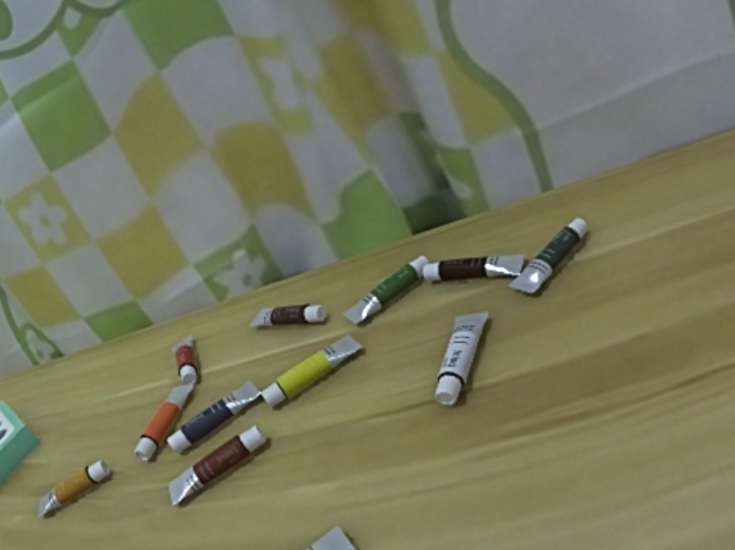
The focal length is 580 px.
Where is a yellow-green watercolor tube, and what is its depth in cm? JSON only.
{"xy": [321, 364], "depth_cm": 32.6}
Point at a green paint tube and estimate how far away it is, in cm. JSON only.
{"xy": [408, 277], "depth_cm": 37.1}
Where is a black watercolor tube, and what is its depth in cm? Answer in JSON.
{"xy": [498, 266], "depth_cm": 34.5}
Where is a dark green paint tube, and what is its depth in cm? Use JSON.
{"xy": [527, 283], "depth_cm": 32.4}
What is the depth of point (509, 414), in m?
0.255
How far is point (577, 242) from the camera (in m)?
0.341
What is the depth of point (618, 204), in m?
0.368
